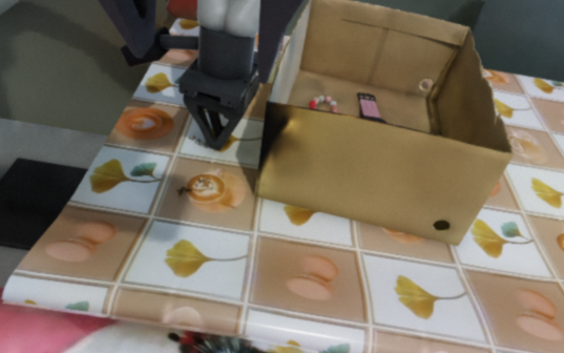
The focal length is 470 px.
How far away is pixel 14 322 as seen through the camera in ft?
1.094

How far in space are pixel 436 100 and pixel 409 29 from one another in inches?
4.76

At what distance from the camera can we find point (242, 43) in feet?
1.505

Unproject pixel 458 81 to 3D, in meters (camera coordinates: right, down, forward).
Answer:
(0.238, -0.128, 0.648)

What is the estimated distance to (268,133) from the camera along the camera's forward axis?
17.85 inches

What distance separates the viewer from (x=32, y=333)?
0.326m

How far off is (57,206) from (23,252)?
0.326 ft

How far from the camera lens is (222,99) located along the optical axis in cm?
46.4

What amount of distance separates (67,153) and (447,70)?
27.14 inches

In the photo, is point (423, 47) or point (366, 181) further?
point (423, 47)

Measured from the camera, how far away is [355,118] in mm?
430

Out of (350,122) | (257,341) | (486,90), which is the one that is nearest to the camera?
(257,341)

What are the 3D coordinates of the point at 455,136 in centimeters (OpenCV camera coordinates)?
(21.8, -5.1, 60.4)

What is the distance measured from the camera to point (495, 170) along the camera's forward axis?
43.8 cm

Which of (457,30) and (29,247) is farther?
(29,247)

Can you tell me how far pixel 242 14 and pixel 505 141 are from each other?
27.3cm

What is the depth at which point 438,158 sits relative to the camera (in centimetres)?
44.1

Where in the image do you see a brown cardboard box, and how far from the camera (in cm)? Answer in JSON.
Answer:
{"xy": [454, 178], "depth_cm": 45.0}
